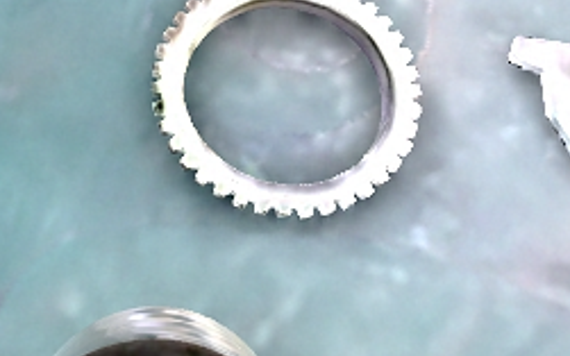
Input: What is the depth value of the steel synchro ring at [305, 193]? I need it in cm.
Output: 20.4 cm
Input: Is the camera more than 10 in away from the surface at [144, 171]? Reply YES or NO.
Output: NO
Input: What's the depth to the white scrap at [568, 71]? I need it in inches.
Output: 9.4 in
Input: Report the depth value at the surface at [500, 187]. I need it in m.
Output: 0.226 m
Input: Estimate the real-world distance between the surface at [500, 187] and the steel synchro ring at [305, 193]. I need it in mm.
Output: 63 mm
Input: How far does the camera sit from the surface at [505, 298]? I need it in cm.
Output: 21.6 cm
